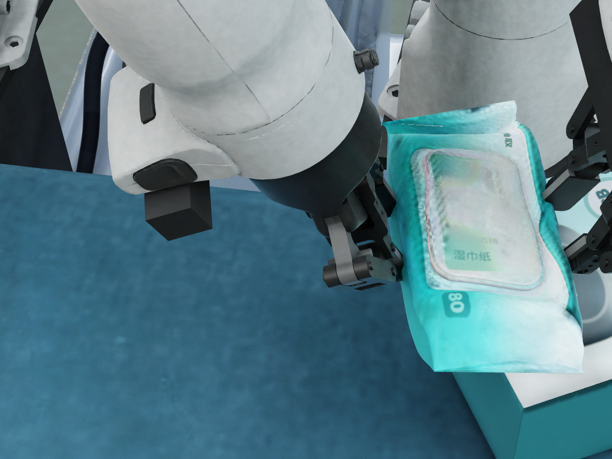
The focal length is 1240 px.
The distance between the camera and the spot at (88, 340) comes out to 90.5 centimeters.
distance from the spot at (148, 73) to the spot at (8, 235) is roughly 48.5 centimeters
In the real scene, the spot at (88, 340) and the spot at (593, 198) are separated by 37.4 centimeters, point to point.
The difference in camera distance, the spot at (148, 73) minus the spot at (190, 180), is -8.4 centimeters.
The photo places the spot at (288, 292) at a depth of 92.6 centimeters.
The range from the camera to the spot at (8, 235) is 96.9 centimeters.
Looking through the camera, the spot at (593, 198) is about 84.7 centimeters away.
